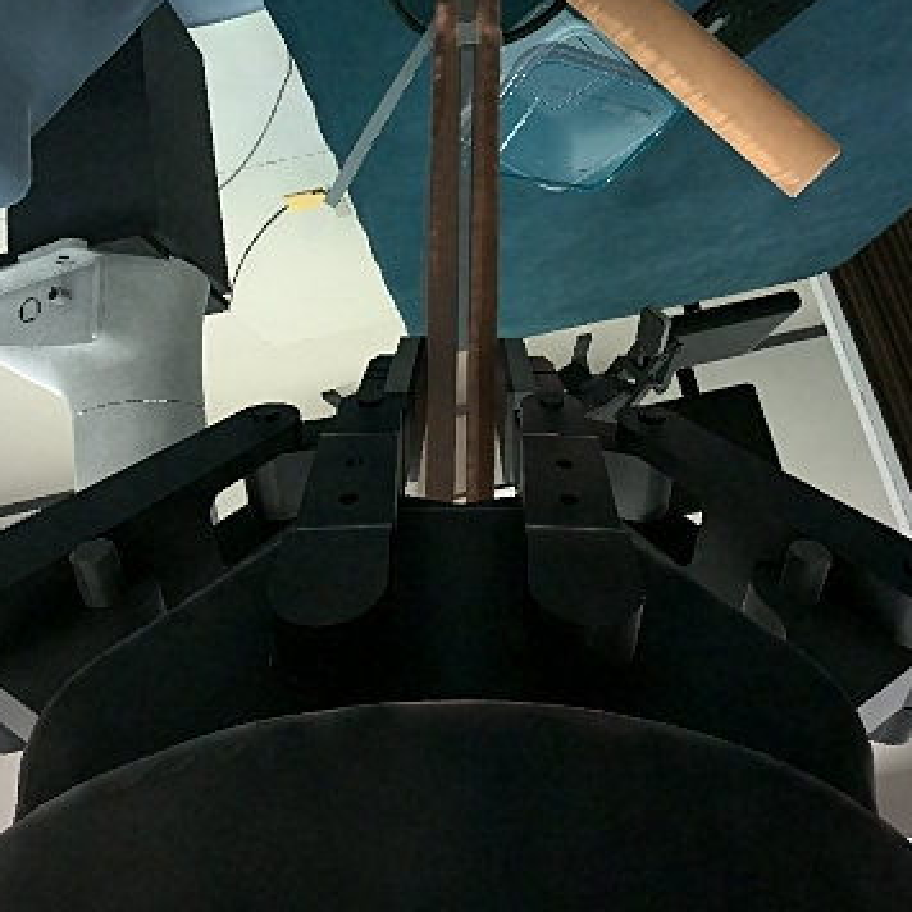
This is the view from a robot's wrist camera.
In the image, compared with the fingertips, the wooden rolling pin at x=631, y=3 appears higher.
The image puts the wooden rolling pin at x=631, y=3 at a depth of 241 mm.
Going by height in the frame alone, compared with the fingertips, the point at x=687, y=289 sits higher.
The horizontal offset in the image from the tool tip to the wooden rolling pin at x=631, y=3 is 68 mm right.
